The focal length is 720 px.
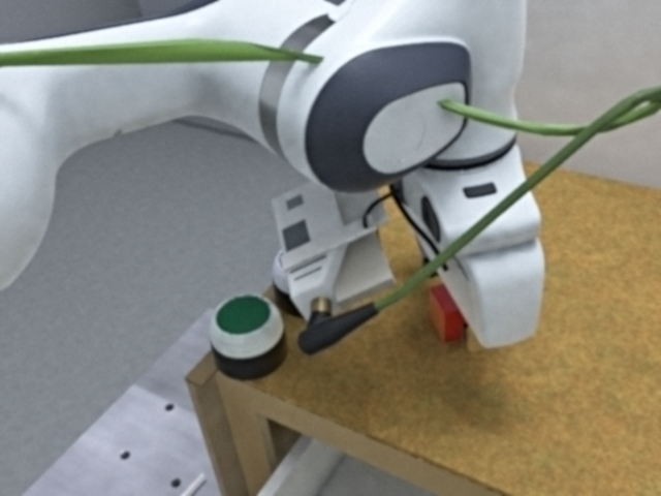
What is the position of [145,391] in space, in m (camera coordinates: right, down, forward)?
(-0.290, 0.224, 1.119)

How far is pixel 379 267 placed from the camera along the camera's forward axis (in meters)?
0.44

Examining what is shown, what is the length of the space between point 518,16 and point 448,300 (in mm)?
246

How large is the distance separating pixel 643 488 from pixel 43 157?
42.5 centimetres

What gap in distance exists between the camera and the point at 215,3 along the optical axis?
443 mm

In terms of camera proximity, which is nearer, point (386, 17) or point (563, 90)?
point (386, 17)

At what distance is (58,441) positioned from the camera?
2100 mm

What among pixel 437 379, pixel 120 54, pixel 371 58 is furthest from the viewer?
pixel 437 379

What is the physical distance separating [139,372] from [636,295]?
75.29 inches

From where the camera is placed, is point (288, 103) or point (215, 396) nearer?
point (288, 103)

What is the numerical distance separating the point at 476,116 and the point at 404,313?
0.27m

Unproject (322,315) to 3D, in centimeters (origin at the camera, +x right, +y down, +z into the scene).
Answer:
(-0.5, 4.1, 43.3)

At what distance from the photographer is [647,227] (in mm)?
691

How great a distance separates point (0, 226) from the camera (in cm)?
28.3

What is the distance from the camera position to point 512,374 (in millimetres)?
566

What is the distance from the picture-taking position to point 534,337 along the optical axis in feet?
1.95

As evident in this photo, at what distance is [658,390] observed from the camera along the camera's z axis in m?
0.54
